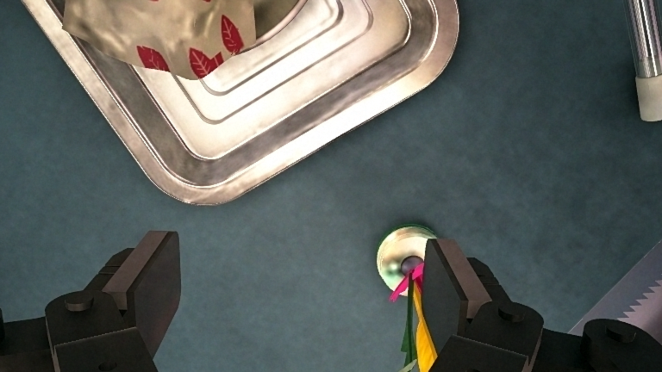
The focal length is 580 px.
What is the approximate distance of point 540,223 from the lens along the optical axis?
0.330m

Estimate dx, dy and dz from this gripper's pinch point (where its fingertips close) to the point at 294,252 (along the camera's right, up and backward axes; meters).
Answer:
(-0.014, -0.017, -0.182)

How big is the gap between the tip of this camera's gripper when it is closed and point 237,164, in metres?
0.162

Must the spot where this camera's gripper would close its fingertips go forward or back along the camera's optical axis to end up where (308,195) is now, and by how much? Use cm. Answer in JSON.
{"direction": "forward", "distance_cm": 17.2}

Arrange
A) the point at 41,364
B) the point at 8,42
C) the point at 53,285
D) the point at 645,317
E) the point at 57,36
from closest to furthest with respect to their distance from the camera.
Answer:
1. the point at 41,364
2. the point at 57,36
3. the point at 8,42
4. the point at 53,285
5. the point at 645,317

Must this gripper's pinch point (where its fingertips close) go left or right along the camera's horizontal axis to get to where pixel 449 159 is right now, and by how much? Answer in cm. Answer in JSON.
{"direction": "right", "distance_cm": 7.3}

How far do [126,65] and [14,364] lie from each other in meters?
0.231

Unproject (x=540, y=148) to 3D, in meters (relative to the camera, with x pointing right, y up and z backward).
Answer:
(0.115, 0.021, -0.317)

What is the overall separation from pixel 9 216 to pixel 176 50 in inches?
6.38

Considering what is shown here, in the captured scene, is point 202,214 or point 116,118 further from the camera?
point 202,214

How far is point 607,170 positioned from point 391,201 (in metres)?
0.120

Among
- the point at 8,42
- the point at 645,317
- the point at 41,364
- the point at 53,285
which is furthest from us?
the point at 645,317

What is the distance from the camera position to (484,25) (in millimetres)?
299

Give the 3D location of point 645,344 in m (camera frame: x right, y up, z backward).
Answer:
(0.056, -0.028, -0.103)

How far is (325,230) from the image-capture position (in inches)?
13.13

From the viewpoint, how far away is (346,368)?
1.180ft

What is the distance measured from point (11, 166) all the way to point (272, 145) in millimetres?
152

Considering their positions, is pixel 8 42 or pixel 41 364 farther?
pixel 8 42

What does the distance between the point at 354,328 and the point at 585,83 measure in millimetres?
192

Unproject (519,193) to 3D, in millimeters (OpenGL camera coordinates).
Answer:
(106, -4, -325)

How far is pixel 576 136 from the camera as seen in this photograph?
1.033 ft

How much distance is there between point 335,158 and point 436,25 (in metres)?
0.089

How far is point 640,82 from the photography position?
295 mm

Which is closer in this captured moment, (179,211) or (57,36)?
(57,36)

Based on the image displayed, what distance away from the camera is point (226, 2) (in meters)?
0.261

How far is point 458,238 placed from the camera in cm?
33.3

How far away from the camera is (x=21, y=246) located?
340 millimetres
